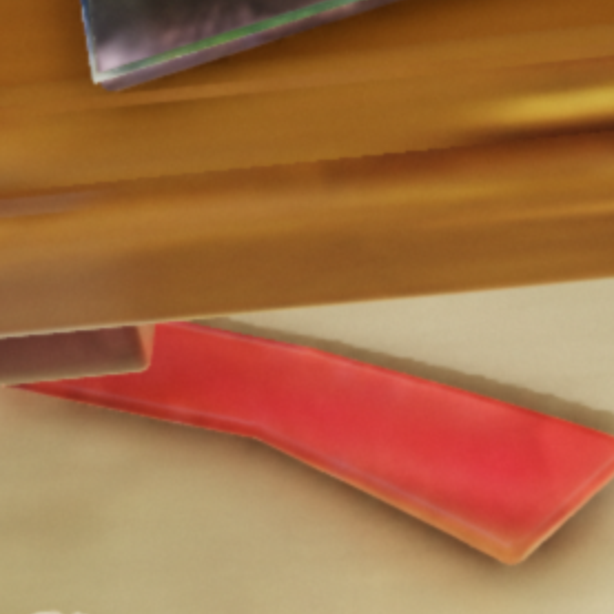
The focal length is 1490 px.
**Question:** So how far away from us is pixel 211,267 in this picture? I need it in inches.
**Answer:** 7.6 in.

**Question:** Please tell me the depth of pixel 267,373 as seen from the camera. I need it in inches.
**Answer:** 12.6 in.

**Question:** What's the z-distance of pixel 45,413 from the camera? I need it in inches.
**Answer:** 13.0 in.

